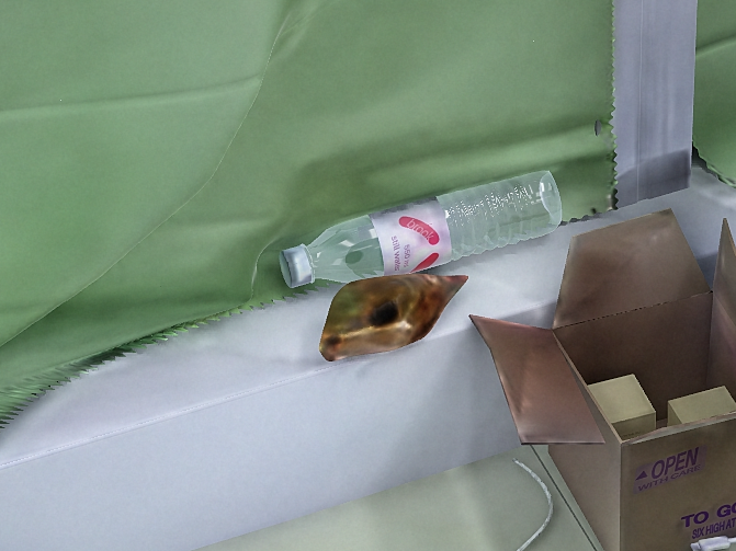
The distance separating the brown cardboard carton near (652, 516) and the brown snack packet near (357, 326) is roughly 0.3 m.
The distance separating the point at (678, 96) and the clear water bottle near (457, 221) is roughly 0.2 m.
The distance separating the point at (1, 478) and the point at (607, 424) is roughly 0.5 m.
